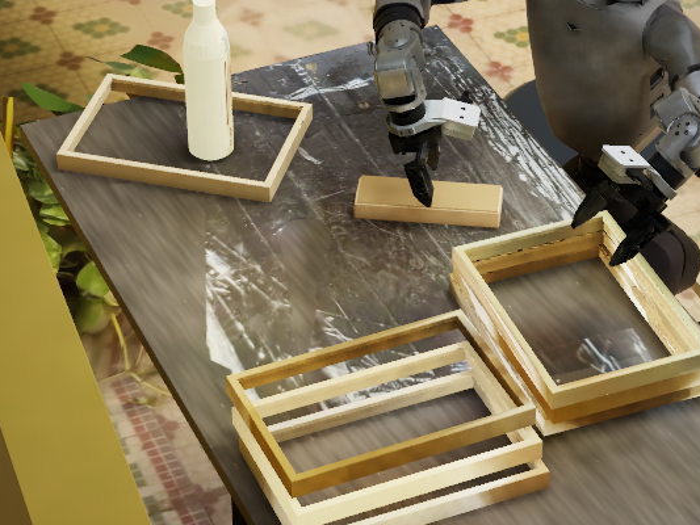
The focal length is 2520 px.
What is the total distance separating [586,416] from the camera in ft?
10.032

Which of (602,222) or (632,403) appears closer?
(632,403)

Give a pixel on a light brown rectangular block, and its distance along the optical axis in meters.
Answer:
[398, 194], 3.392 meters

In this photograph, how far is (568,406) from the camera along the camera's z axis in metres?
3.020

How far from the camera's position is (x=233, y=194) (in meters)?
3.440

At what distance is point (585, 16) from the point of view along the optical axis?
11.168 ft

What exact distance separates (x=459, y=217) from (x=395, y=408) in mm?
382

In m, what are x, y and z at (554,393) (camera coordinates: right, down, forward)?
(0.244, 0.155, 2.996)

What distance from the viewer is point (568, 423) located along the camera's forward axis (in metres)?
3.053

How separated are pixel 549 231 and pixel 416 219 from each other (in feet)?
0.707

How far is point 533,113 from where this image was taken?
4038 millimetres

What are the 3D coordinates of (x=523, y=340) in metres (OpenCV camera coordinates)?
(0.211, 0.095, 3.072)

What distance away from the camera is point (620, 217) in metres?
3.627

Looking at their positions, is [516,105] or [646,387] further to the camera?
[516,105]

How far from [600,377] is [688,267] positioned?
64.9 cm

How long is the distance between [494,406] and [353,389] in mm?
173

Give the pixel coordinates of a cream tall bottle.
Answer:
[196, 47]

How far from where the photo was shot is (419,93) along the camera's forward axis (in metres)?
3.280

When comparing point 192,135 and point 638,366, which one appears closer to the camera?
point 638,366
